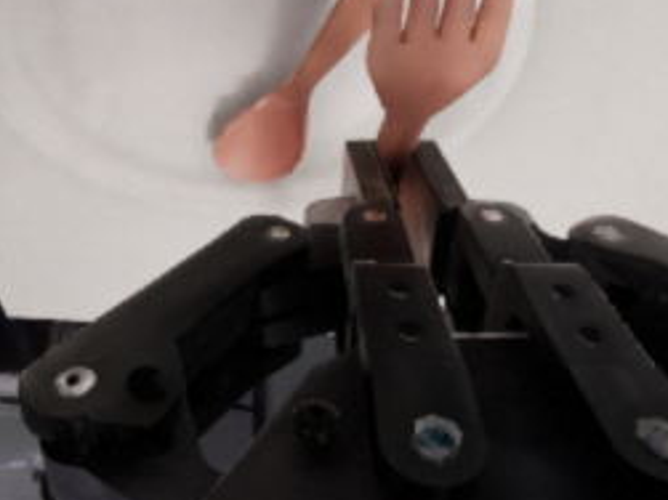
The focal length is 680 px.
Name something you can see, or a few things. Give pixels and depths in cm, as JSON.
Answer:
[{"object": "pink spoon", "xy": [264, 147], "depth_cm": 26.5}, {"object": "pink fork", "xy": [435, 59], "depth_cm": 13.2}]

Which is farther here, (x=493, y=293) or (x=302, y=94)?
(x=302, y=94)

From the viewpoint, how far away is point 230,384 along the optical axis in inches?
4.62

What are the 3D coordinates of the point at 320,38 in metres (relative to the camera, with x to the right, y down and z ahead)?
(-0.005, -0.061, 0.196)

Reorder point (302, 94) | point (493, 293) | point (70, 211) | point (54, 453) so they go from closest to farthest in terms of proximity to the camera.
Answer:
1. point (54, 453)
2. point (493, 293)
3. point (302, 94)
4. point (70, 211)

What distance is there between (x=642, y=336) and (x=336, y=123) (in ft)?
0.540

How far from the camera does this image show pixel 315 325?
128 millimetres

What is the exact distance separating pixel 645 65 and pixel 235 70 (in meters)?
0.143

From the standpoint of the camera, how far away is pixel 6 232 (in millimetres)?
329

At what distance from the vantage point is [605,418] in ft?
0.272

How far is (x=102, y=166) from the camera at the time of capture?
25.4 centimetres

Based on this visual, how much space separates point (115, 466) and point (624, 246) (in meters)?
0.091

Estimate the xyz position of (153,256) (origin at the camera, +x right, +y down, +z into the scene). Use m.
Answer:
(-0.101, 0.003, 0.362)

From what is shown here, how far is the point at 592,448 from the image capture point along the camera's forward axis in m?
0.084

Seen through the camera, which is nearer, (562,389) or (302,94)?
(562,389)

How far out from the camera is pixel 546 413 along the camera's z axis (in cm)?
9.1

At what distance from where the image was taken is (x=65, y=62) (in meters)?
0.223

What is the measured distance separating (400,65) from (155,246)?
0.808 feet
